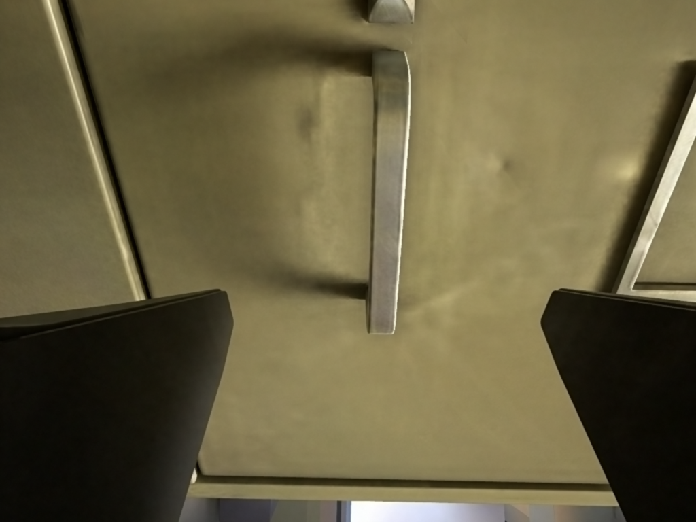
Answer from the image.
(1) Compare the point at (494, 259) with the point at (187, 100): which one is closer to the camera?
Solution: The point at (187, 100).
(2) Give me the depth of the point at (163, 274). Give it in cm.
Solution: Approx. 19.2 centimetres.
(3) Which one is more distant from the lens: the point at (401, 482) or the point at (319, 81)?
Solution: The point at (401, 482).
(4) How much distance separates the camera from the point at (257, 90)? Give it in cm.
Solution: Approx. 15.1 centimetres.
